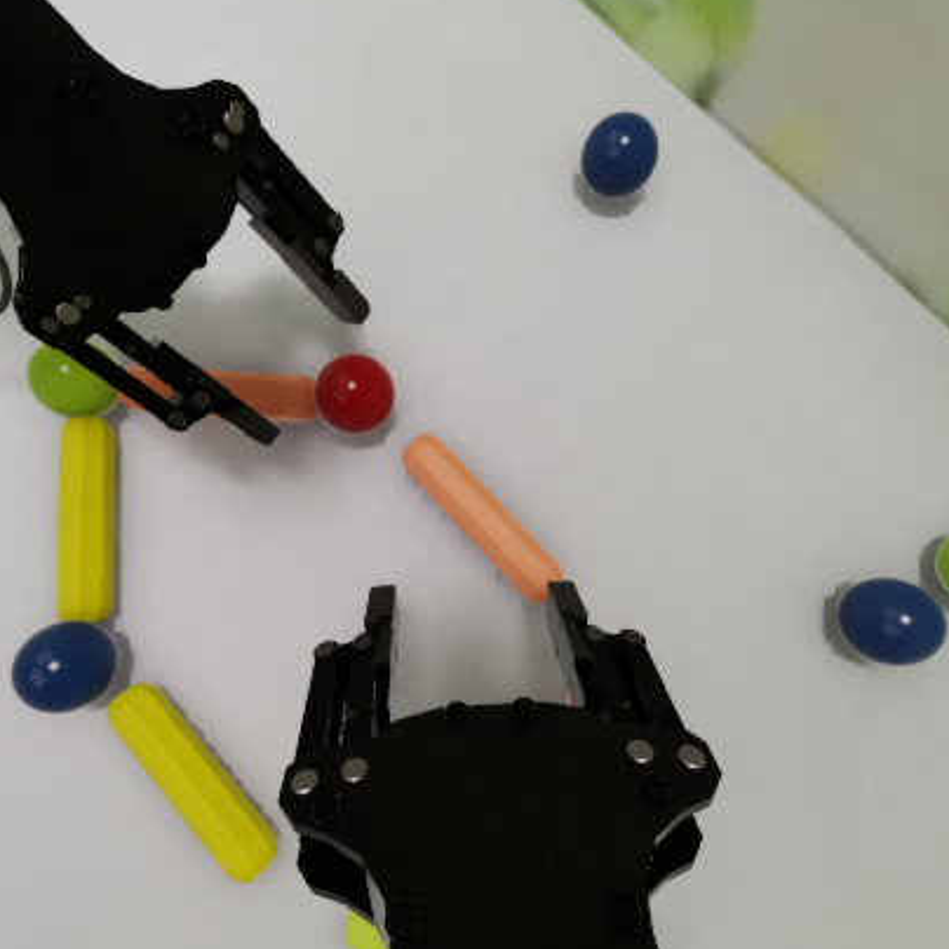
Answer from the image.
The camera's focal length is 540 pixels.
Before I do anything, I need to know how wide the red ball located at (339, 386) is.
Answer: 3.2 centimetres
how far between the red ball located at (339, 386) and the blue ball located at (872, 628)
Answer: 22.1 centimetres
